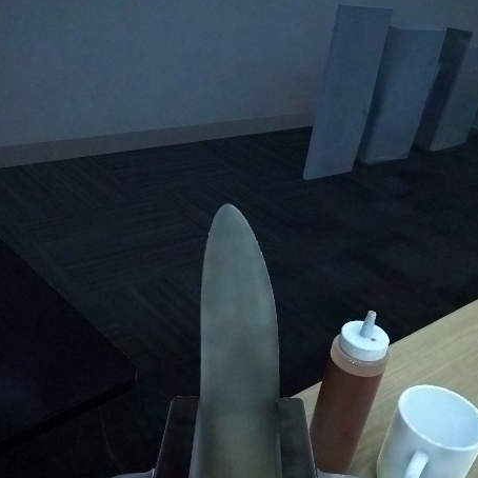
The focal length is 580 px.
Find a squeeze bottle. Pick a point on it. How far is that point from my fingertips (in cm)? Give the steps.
Where the fingertips would meet: at (238, 430), depth ≈ 14.2 cm
Squeeze bottle: at (351, 393), depth ≈ 48.3 cm
Forward = object depth - fingertip depth = 48.3 - 14.2 = 34.1 cm
Right of the fingertips ≈ 8.8 cm
Down from the fingertips ≈ 5.0 cm
Distance = sqrt(forward^2 + right^2 + down^2) = sqrt(34.1^2 + 8.8^2 + 5.0^2) = 35.6 cm
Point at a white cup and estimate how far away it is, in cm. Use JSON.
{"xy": [445, 451], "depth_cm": 47.4}
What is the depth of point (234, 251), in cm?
12.7
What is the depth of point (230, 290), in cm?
13.0
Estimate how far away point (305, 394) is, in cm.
63.6
